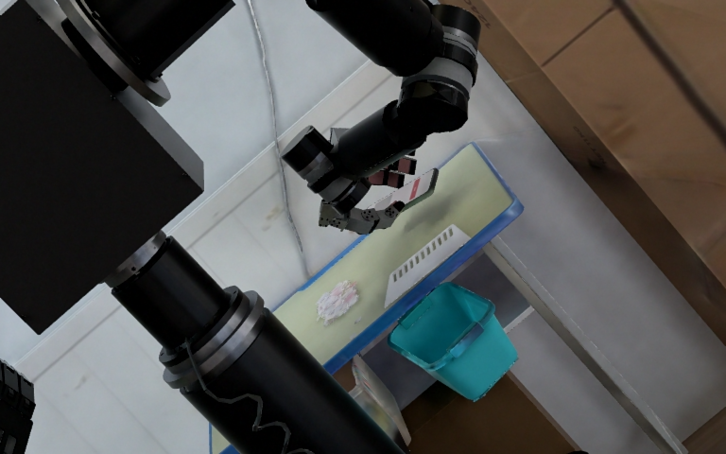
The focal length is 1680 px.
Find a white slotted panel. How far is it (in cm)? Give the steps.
Location: (391, 291)
Edge pixels: (386, 291), (462, 230)
Size in pixels = √((462 − 386)² + (291 − 230)²) = 97 px
Real size ≈ 16.0 cm
Distance = focal length × real size / size in pixels = 1680 × 16.0 / 97 = 277.1 cm
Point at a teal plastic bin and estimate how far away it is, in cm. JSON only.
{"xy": [460, 355], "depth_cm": 258.8}
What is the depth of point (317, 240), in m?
3.109
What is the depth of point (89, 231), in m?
2.183
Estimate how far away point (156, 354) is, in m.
3.138
